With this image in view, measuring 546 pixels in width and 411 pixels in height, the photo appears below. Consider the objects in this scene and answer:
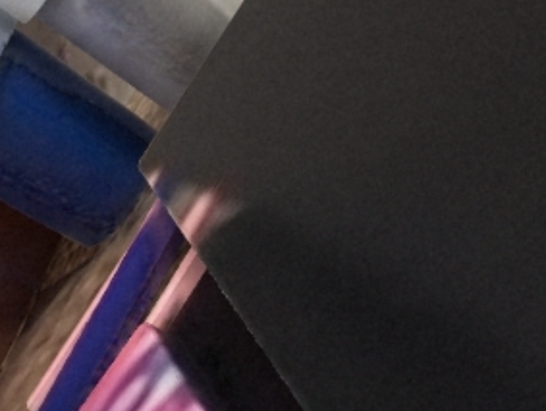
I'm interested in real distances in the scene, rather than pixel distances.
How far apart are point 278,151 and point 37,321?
0.125 m

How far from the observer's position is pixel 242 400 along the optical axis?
0.297ft

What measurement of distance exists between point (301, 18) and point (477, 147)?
62 millimetres

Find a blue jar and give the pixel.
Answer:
(64,172)

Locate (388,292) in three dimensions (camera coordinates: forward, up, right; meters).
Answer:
(0.069, -0.009, 0.012)

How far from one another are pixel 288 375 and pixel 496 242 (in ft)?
0.088

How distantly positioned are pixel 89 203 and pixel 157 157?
4.0cm

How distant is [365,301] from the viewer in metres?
0.071

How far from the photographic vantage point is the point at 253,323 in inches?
3.32

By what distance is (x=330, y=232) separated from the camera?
0.272 ft

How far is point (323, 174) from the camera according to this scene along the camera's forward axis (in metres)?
0.091

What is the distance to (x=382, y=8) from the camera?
0.340ft

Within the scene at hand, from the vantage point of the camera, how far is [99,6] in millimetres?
156

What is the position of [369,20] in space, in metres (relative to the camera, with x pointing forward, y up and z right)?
(0.105, 0.027, 0.014)

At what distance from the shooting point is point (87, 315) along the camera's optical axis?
0.492 ft
